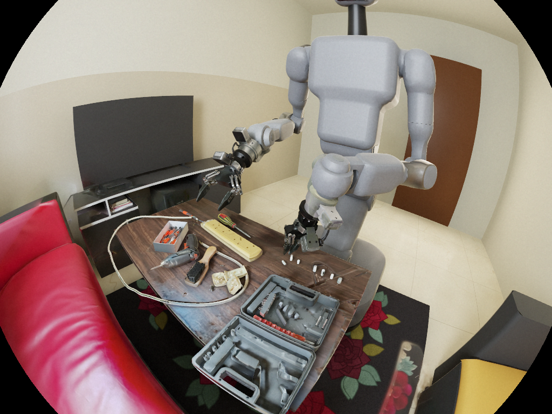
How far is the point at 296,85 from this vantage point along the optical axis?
0.732 meters

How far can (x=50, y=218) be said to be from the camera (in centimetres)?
52.7

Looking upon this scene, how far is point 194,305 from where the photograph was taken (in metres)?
0.467

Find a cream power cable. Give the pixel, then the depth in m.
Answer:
(147, 296), 0.459 m

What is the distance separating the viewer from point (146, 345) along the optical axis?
26.71 inches

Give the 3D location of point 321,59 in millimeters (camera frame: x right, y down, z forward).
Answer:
(146, -473, 537)

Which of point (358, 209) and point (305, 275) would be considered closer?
point (305, 275)

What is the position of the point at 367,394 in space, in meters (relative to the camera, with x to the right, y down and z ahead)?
(0.383, 0.788, 0.552)

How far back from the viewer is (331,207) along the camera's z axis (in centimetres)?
46.3

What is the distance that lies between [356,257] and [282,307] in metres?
0.655

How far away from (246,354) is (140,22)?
6.208 feet

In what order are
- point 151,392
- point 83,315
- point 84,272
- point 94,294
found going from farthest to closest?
point 84,272
point 94,294
point 83,315
point 151,392

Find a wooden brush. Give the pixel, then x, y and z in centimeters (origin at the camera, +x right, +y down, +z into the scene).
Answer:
(198, 270), at (-22.6, 18.6, 55.3)

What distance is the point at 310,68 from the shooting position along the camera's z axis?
58.0 centimetres

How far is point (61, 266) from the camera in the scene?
1.610 ft

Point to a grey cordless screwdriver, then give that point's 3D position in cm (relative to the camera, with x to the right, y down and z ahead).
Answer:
[169, 261], at (-32.7, 16.8, 56.4)

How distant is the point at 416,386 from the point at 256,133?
127.2cm

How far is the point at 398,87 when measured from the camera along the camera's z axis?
499 millimetres

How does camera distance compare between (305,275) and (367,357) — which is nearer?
(305,275)

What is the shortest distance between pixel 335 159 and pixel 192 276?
18.95 inches
